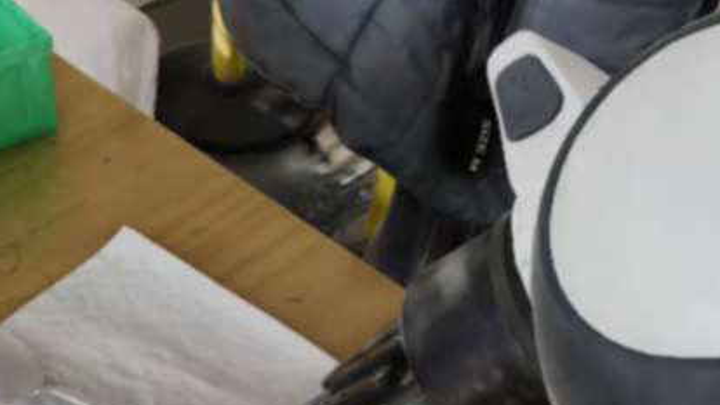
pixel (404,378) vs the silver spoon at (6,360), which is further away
The silver spoon at (6,360) is further away.
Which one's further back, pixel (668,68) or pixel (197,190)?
That would be pixel (197,190).
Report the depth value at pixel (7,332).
The camera is 50.0 centimetres from pixel (7,332).
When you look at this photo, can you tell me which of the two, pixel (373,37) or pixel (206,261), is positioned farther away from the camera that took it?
Pixel (373,37) is the farther one.
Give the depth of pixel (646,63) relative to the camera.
Maybe 19.9 centimetres.
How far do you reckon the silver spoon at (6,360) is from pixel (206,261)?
They're about 11.2 centimetres apart.
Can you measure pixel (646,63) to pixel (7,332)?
37.6 centimetres
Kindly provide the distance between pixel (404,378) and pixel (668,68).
Straight line: 21.6 centimetres.
